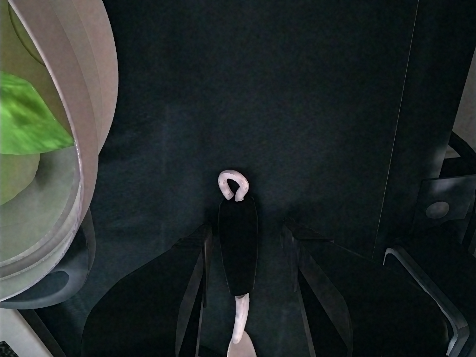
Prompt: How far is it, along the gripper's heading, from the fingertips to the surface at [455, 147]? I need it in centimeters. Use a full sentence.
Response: To be level with the surface at [455, 147], the gripper must still advance 2.4 cm.

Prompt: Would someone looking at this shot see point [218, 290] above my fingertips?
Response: No.

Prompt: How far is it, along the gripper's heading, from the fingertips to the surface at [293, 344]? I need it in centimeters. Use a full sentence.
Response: To be level with the surface at [293, 344], the gripper must still advance 1.6 cm.

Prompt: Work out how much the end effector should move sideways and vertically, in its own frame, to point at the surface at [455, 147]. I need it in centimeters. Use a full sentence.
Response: In the tool frame, pointing the fingers straight at the surface at [455, 147] calls for a shift of 9.9 cm right and 2.9 cm up.

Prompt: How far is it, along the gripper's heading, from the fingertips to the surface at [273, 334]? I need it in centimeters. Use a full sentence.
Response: To be level with the surface at [273, 334], the gripper must still advance 1.4 cm.

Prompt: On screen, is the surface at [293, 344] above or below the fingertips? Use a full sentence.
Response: The surface at [293, 344] appears below the fingertips in the photo.

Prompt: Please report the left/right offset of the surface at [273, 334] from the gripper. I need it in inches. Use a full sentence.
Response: Relative to the jaws, the side-to-side position of the surface at [273, 334] is 0.7 in right.

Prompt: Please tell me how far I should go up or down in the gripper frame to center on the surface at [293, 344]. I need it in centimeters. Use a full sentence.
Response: The up/down move of the end effector in its own frame that lines it up with the surface at [293, 344] is 10.3 cm down.

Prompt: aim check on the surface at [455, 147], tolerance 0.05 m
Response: no

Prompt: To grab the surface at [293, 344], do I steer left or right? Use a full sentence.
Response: Relative to my fingers, the surface at [293, 344] is on my right.

